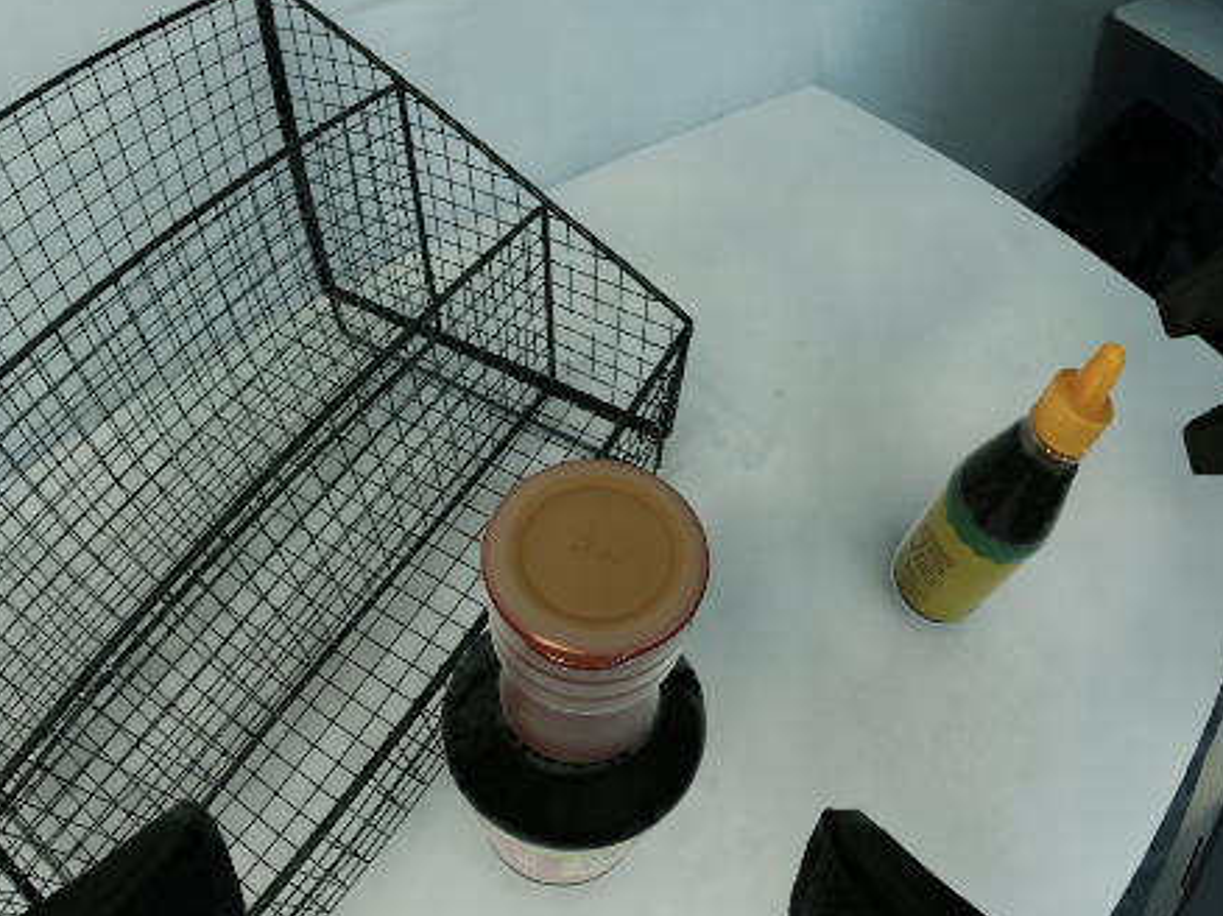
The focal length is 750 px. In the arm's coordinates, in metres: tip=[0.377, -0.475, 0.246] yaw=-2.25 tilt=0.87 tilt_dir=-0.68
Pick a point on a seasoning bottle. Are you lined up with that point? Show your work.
Seasoning bottle: at (559, 735)
Going straight down, the gripper lands at: (533, 914)
Offset right in the image: about 0.007 m
Offset up in the image: about 0.029 m
Image right, in the arm's axes = (cos(yaw), sin(yaw)) = (cos(-2.25), sin(-2.25)) = (-0.628, -0.778)
Image up, in the arm's axes = (-sin(yaw), cos(yaw)) = (0.778, -0.628)
Move = offset right * image right + offset up * image up = 0.007 * (-0.628, -0.778) + 0.029 * (0.778, -0.628) = (0.018, -0.024) m
New position = tip + move = (0.377, -0.475) + (0.018, -0.024) = (0.395, -0.499) m
Distance to move = sqrt(0.018^2 + (-0.024)^2) = 0.030 m
Lined up (within 0.02 m)? 0.030 >= 0.02, so no
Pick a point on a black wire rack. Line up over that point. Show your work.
Black wire rack: at (280, 85)
Going straight down, the gripper lands at: (533, 914)
Offset right in the image: about -0.127 m
Offset up in the image: about 0.337 m
Image right, in the arm's axes = (cos(yaw), sin(yaw)) = (cos(-2.25), sin(-2.25)) = (-0.628, -0.778)
Image up, in the arm's axes = (-sin(yaw), cos(yaw)) = (0.778, -0.628)
Move = offset right * image right + offset up * image up = -0.127 * (-0.628, -0.778) + 0.337 * (0.778, -0.628) = (0.342, -0.113) m
New position = tip + move = (0.377, -0.475) + (0.342, -0.113) = (0.719, -0.588) m
Distance to move = sqrt(0.342^2 + (-0.113)^2) = 0.360 m
Lined up already (within 0.02 m)? 0.360 >= 0.02, so no
